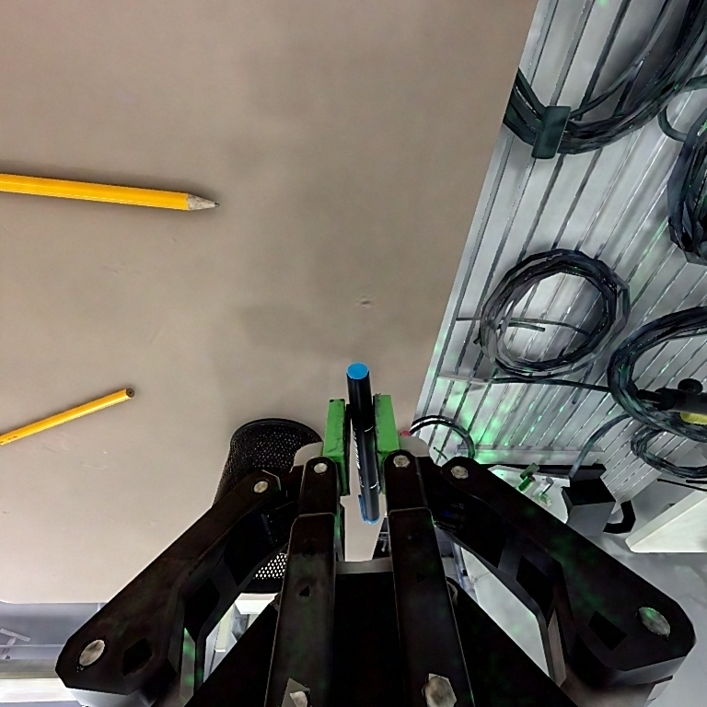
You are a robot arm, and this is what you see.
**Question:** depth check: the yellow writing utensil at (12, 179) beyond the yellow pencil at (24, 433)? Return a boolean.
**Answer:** False

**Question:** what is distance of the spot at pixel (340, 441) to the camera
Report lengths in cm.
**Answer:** 12.3 centimetres

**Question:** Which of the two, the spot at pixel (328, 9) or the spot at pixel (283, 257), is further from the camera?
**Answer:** The spot at pixel (283, 257)

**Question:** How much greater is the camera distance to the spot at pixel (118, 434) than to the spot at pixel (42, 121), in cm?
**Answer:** 13.2 centimetres

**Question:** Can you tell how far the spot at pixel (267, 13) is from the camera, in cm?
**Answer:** 12.1 centimetres

